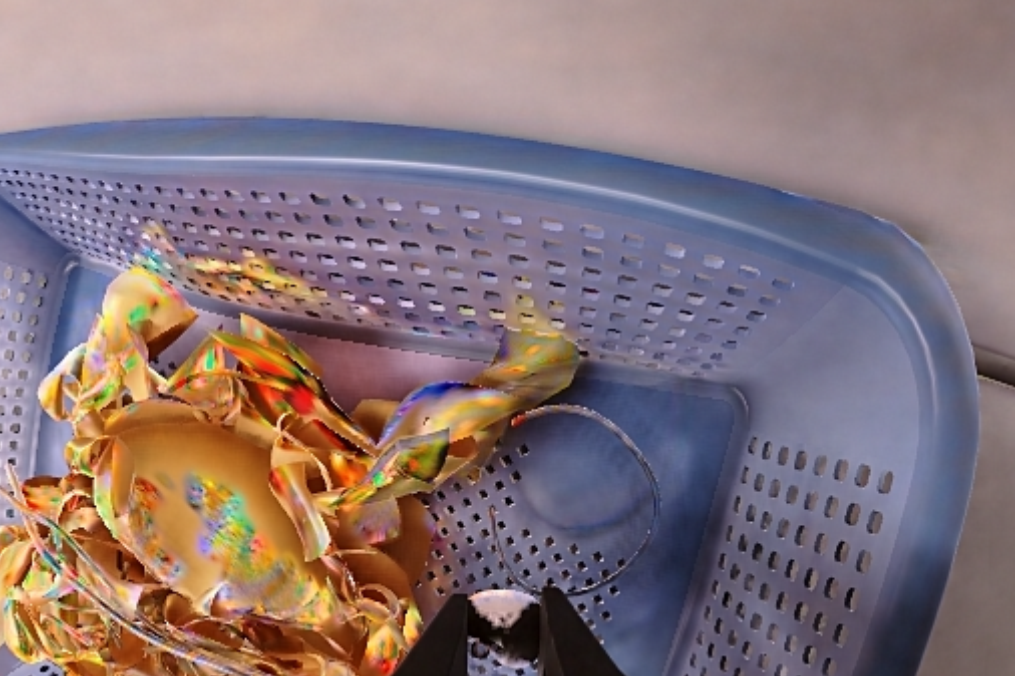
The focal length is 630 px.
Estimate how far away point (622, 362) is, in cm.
14.6
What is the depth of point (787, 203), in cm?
8.7
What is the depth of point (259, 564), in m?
0.12
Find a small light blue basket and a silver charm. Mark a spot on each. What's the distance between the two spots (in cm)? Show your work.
Small light blue basket: at (889, 335), depth ≈ 9.1 cm
Silver charm: at (506, 628), depth ≈ 10.5 cm
Offset in the image plane ≈ 8.0 cm
Depth offset = 10.5 − 9.1 = 1.4 cm
Total distance = √(offset in the image plane² + depth offset²) = √(8.0² + 1.4²) = 8.1 cm
